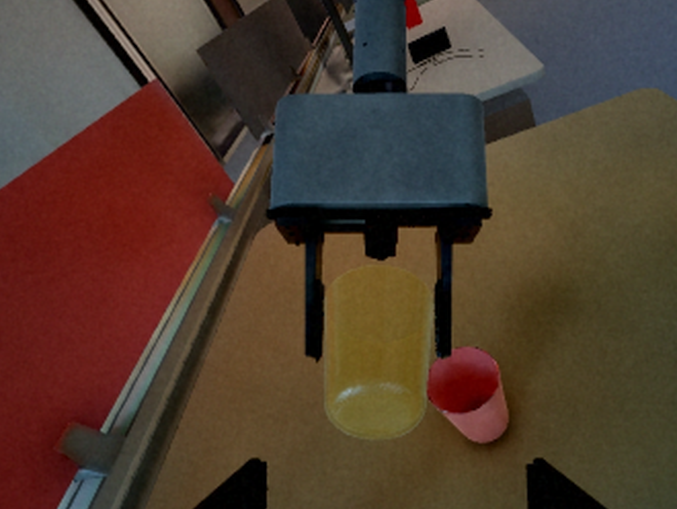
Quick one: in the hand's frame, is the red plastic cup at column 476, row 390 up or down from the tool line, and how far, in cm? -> 2.1 cm down.
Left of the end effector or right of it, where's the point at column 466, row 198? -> Right.
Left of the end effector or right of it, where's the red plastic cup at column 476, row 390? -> Right.
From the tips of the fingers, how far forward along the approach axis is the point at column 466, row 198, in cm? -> 11.8 cm.
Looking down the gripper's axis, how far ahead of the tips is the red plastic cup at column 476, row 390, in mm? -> 341 mm.
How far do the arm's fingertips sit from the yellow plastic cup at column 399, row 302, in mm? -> 122 mm.
